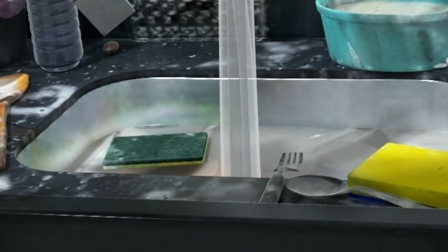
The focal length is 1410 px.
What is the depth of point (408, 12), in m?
1.491
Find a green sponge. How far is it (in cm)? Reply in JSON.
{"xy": [133, 148], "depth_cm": 145.8}
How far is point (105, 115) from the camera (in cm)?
152.1
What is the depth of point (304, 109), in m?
1.485
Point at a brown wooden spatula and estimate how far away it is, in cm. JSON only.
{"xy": [10, 87], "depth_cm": 149.6}
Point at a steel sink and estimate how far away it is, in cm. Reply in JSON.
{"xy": [390, 96], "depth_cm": 145.3}
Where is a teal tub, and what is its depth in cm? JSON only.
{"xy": [395, 13], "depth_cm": 149.1}
